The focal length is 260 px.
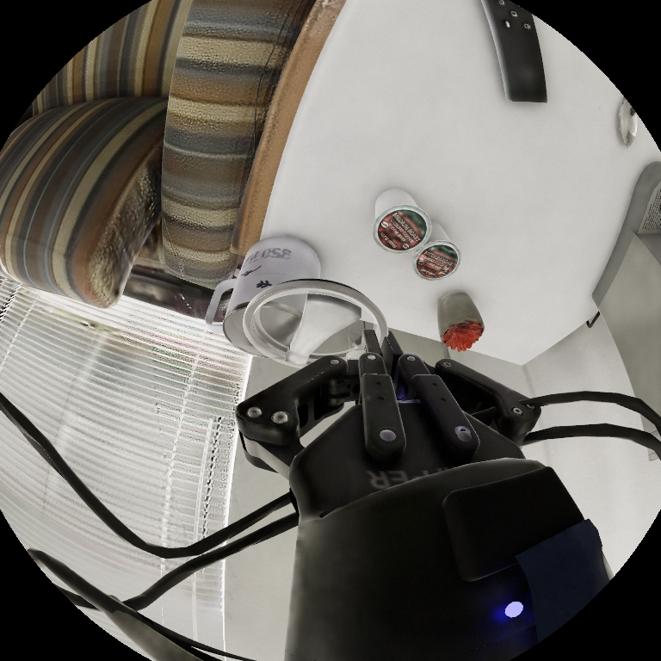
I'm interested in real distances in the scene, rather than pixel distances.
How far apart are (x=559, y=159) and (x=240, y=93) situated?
320 millimetres

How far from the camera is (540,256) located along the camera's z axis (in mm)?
246

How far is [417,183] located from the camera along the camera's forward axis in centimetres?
20.1

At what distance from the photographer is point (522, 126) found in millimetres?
130

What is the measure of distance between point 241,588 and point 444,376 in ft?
2.172

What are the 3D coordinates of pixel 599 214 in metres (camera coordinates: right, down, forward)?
(0.335, -0.144, 0.171)

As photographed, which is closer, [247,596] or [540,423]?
[247,596]

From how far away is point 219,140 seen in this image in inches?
8.12

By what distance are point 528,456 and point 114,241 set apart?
100.1 centimetres

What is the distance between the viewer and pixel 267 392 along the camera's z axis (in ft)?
0.310

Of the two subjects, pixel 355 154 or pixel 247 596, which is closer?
pixel 355 154

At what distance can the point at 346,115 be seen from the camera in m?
0.154

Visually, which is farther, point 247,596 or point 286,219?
point 247,596

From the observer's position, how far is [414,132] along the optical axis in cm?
16.1

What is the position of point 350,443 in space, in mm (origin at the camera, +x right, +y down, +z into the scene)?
(6, 35, 76)

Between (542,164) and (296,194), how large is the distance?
24.9 cm

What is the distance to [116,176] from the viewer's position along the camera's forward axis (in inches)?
7.64

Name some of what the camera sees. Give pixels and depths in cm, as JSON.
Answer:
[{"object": "black remote control", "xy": [508, 96], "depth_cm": 10.8}]
